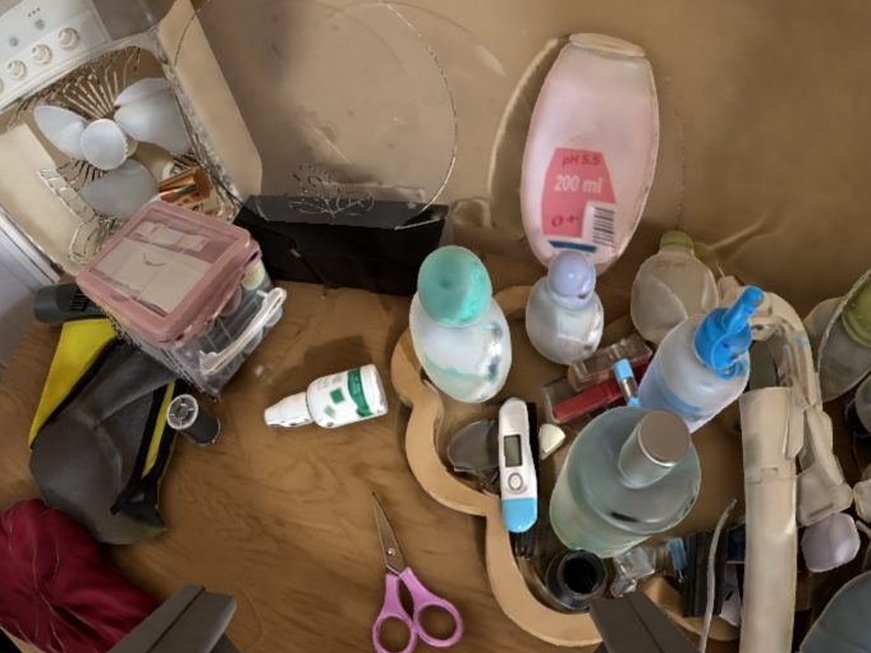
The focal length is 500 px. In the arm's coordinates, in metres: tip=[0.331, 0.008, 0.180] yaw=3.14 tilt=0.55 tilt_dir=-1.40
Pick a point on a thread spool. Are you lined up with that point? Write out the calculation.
Thread spool: at (197, 424)
Spot straight below the gripper: (459, 605)
Error right in the image ≈ -0.163 m
Error up in the image ≈ 0.101 m
Image right, in the arm's axes = (cos(yaw), sin(yaw)) = (cos(3.14), sin(3.14)) = (-1.000, 0.002)
Image up, in the arm's axes = (-sin(yaw), cos(yaw)) = (-0.002, -1.000)
Move = error right × image right + error up × image up = -0.163 × (-1.000, 0.002) + 0.101 × (-0.002, -1.000) = (0.163, -0.101) m
New position = tip + move = (0.331, 0.008) + (0.163, -0.101) = (0.494, -0.093) m
Distance to move = √(0.163² + (-0.101)²) = 0.192 m
Lined up (within 0.02 m)? 0.192 ≥ 0.02, so no
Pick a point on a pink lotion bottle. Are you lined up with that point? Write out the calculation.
Pink lotion bottle: at (590, 198)
Spot straight below the gripper: (459, 605)
Error right in the image ≈ 0.088 m
Error up in the image ≈ 0.218 m
Image right, in the arm's axes = (cos(yaw), sin(yaw)) = (cos(3.14), sin(3.14)) = (-1.000, 0.002)
Image up, in the arm's axes = (-sin(yaw), cos(yaw)) = (-0.002, -1.000)
Move = error right × image right + error up × image up = 0.088 × (-1.000, 0.002) + 0.218 × (-0.002, -1.000) = (-0.088, -0.218) m
New position = tip + move = (0.331, 0.008) + (-0.088, -0.218) = (0.243, -0.210) m
Distance to move = √((-0.088)² + (-0.218)²) = 0.235 m
Lined up (within 0.02 m)? 0.235 ≥ 0.02, so no
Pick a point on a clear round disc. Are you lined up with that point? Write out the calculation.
Clear round disc: at (293, 51)
Spot straight below the gripper: (459, 605)
Error right in the image ≈ -0.074 m
Error up in the image ≈ 0.262 m
Image right, in the arm's axes = (cos(yaw), sin(yaw)) = (cos(3.14), sin(3.14)) = (-1.000, 0.002)
Image up, in the arm's axes = (-sin(yaw), cos(yaw)) = (-0.002, -1.000)
Move = error right × image right + error up × image up = -0.074 × (-1.000, 0.002) + 0.262 × (-0.002, -1.000) = (0.073, -0.262) m
New position = tip + move = (0.331, 0.008) + (0.073, -0.262) = (0.404, -0.254) m
Distance to move = √(0.073² + (-0.262)²) = 0.272 m
Lined up (within 0.02 m)? 0.272 ≥ 0.02, so no
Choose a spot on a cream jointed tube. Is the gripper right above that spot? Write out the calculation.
Cream jointed tube: at (775, 409)
Spot straight below the gripper: (459, 605)
Error right in the image ≈ 0.173 m
Error up in the image ≈ 0.082 m
Image right, in the arm's axes = (cos(yaw), sin(yaw)) = (cos(3.14), sin(3.14)) = (-1.000, 0.002)
Image up, in the arm's axes = (-sin(yaw), cos(yaw)) = (-0.002, -1.000)
Move = error right × image right + error up × image up = 0.173 × (-1.000, 0.002) + 0.082 × (-0.002, -1.000) = (-0.173, -0.082) m
New position = tip + move = (0.331, 0.008) + (-0.173, -0.082) = (0.158, -0.074) m
Distance to move = √((-0.173)² + (-0.082)²) = 0.191 m
Lined up (within 0.02 m)? 0.191 ≥ 0.02, so no
